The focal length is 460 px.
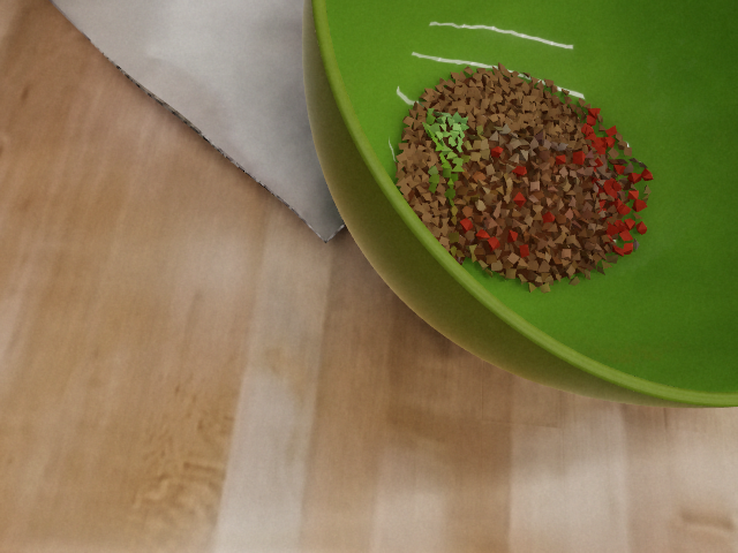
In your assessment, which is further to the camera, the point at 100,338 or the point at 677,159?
the point at 677,159

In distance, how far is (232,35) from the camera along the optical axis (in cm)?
19.0

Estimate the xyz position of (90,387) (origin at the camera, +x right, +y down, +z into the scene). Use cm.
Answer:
(-8.9, 3.6, 14.7)

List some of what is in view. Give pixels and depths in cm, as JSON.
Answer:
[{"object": "brown granules", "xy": [520, 221], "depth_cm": 19.0}]

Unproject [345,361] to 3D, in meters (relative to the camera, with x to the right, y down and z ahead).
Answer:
(-0.009, 0.031, 0.170)

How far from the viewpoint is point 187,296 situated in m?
0.162

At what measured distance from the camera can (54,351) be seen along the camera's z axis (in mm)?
147

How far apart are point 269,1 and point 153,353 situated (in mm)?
155

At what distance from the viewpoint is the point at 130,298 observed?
0.516 feet

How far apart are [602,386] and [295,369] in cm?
10.3

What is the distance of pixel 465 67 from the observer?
0.672 feet

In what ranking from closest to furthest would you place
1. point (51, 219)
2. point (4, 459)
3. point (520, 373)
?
point (520, 373), point (4, 459), point (51, 219)

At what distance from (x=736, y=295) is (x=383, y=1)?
0.164 metres

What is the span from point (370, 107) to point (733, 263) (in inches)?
5.82

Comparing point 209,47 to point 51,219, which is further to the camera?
point 209,47

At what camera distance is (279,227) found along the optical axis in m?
0.177

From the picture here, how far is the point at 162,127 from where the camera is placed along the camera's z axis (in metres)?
0.176

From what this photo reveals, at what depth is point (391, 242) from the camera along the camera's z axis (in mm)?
98
